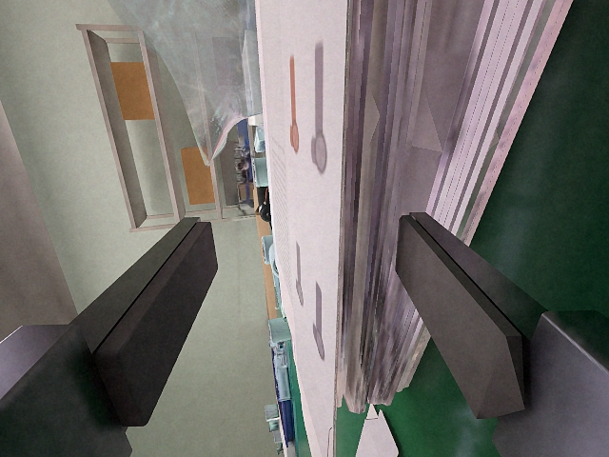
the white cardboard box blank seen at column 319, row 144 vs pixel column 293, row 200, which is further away Pixel column 293, row 200
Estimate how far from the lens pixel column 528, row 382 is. 3.7 cm
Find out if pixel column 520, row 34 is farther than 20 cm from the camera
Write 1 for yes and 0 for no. 0
